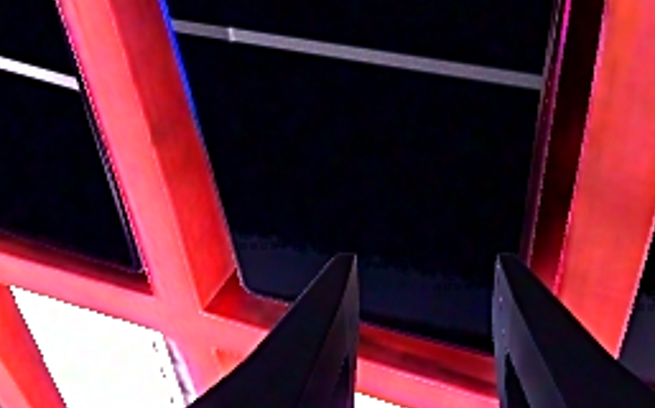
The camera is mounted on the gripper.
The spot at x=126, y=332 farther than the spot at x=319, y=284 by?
Approx. 15.4 centimetres
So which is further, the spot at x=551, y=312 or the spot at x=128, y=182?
The spot at x=128, y=182
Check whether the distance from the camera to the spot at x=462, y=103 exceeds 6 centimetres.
Yes
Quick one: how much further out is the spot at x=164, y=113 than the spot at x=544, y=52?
Approx. 5.7 centimetres
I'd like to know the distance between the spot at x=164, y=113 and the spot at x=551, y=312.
Approx. 10.8 centimetres
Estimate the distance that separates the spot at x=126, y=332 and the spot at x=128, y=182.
Approx. 9.1 centimetres
